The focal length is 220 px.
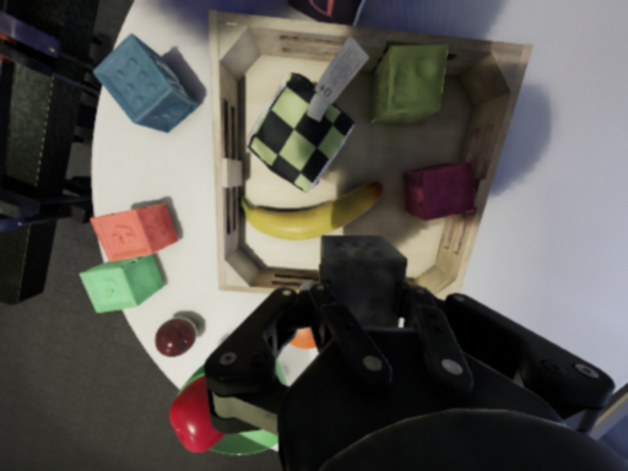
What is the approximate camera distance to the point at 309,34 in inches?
7.87

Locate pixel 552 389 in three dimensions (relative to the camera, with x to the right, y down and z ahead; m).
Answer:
(0.079, 0.051, 0.071)

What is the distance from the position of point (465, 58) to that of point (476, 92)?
4.5 cm

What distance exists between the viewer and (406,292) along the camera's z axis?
132 mm

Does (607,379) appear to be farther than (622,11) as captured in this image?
No

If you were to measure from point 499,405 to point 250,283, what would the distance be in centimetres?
24.8

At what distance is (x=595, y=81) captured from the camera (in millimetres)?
253

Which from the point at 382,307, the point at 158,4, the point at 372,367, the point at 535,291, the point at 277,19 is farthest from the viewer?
the point at 535,291

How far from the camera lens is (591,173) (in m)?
0.28

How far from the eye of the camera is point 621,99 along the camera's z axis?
0.26 metres

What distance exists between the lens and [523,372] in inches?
3.15

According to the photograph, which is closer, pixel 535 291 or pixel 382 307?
pixel 382 307

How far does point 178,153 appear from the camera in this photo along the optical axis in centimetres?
27.3

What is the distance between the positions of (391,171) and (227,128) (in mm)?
201

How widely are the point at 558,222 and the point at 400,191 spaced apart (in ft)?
0.75

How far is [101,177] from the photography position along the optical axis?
280 millimetres

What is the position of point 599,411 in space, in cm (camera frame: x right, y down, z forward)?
(9.3, 5.7, 7.0)

